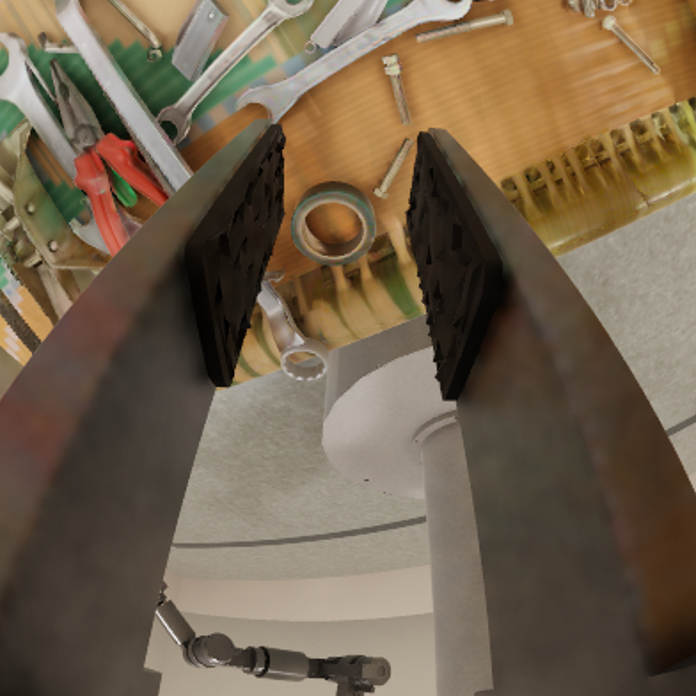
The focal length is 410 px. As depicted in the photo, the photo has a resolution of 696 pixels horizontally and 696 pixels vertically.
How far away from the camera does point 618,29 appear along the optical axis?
0.147m

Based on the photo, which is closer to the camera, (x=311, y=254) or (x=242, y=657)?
(x=311, y=254)

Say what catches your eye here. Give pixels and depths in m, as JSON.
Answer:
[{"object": "red handled pliers", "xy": [118, 157], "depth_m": 0.199}, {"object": "open end wrench", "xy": [435, 2], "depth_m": 0.150}, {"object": "long silver ring spanner", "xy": [121, 84], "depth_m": 0.164}, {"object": "tape roll", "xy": [343, 251], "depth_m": 0.254}, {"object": "scissor car jack", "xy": [15, 196], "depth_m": 0.198}]

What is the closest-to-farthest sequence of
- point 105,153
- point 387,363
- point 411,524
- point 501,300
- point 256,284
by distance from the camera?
point 501,300 < point 256,284 < point 105,153 < point 387,363 < point 411,524

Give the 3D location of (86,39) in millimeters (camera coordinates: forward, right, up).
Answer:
(144, -143, 159)

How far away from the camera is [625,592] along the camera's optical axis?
0.66 inches

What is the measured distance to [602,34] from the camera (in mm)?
156

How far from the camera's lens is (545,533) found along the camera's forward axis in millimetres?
27

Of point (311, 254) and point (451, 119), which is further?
point (311, 254)

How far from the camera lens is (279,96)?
19.1 centimetres

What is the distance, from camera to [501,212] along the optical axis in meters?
0.047

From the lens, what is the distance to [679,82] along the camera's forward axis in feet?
0.547

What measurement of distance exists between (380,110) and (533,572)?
229mm

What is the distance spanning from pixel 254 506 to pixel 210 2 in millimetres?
1720

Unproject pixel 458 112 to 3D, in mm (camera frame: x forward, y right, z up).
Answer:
(200, 64, 130)

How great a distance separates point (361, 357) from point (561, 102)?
48.9 cm

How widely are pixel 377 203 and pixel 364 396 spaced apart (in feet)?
1.415

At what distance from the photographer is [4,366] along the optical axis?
0.187 m
